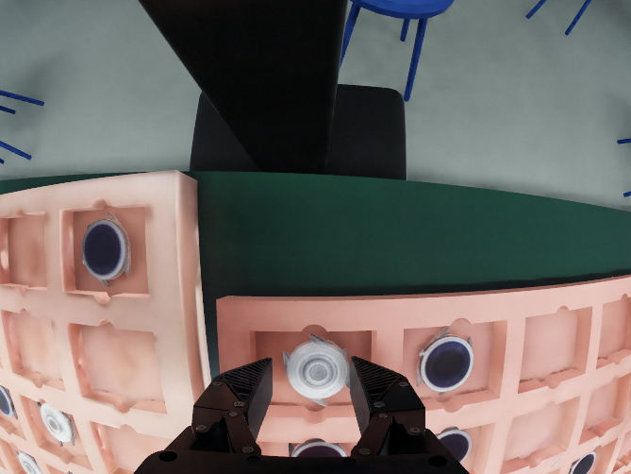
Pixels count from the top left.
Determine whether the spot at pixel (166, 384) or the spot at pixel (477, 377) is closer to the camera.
the spot at pixel (166, 384)

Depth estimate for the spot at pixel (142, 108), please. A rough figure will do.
98 centimeters

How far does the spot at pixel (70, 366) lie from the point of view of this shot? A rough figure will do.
17 centimeters

